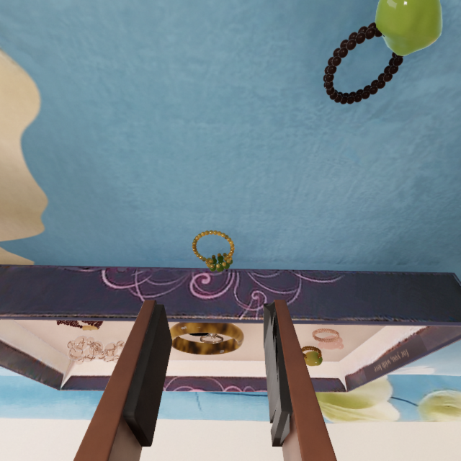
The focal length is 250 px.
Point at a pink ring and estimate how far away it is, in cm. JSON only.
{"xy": [336, 340], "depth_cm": 21.2}
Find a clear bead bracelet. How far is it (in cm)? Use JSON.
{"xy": [94, 347], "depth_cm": 21.6}
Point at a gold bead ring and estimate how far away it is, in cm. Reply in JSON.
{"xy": [211, 265], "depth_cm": 12.9}
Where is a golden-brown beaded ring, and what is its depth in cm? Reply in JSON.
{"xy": [312, 359], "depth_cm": 24.6}
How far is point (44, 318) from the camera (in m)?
0.125
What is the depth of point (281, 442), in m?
0.075
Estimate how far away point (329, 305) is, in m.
0.134
